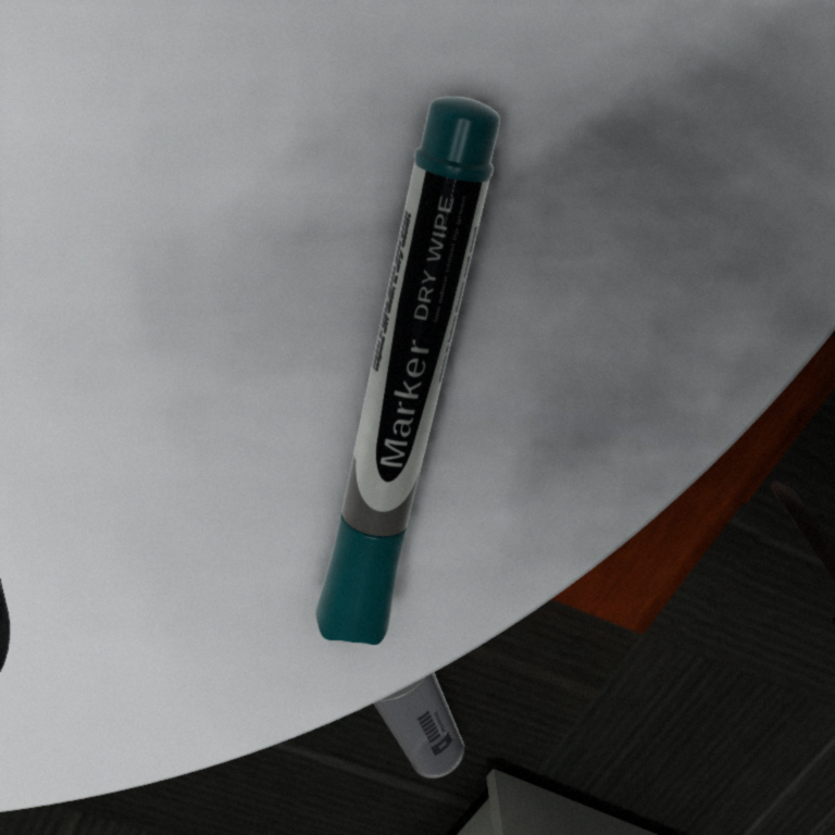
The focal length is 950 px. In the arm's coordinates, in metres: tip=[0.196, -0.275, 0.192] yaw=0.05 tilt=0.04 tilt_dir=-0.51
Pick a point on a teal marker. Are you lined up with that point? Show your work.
Teal marker: pixel (450, 219)
Where the gripper would land: (415, 217)
Error right in the picture ~ 0.007 m
Error up in the picture ~ 0.000 m
Picture right, in the arm's axes = (cos(yaw), sin(yaw)) = (cos(0.05), sin(0.05)) = (0.999, 0.050)
Picture up, in the arm's axes = (-sin(yaw), cos(yaw)) = (-0.050, 0.999)
Move = error right * picture right + error up * picture up = 0.007 * (0.999, 0.050) + 0.000 * (-0.050, 0.999) = (0.007, 0.000) m
Target = tip + move = (0.196, -0.275) + (0.007, 0.000) = (0.203, -0.275) m
Length of the move = sqrt(0.007**2 + 0.000**2) = 0.007 m
Lined up (within 0.02 m)? 0.007 < 0.02, so yes
